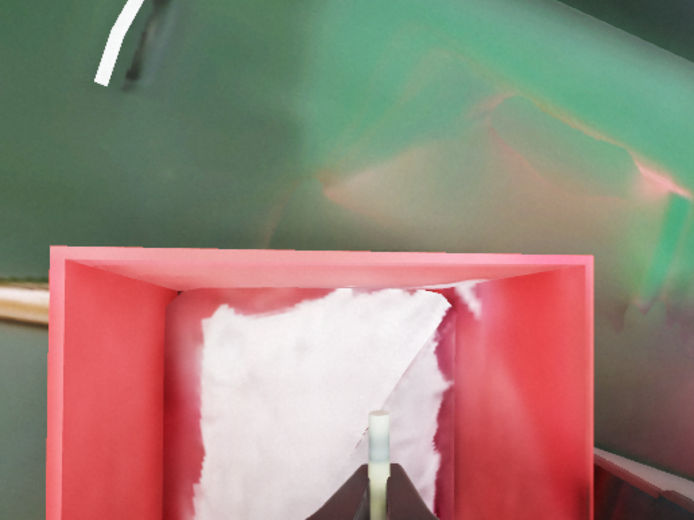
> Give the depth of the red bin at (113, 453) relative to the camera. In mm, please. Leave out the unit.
97
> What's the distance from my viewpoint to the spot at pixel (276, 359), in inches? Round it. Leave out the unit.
5
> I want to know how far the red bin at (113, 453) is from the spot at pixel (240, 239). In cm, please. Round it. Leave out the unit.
7
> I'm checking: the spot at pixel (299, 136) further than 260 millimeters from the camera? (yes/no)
no
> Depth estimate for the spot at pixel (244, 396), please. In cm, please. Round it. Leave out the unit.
13
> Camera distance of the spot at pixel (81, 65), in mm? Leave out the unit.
144
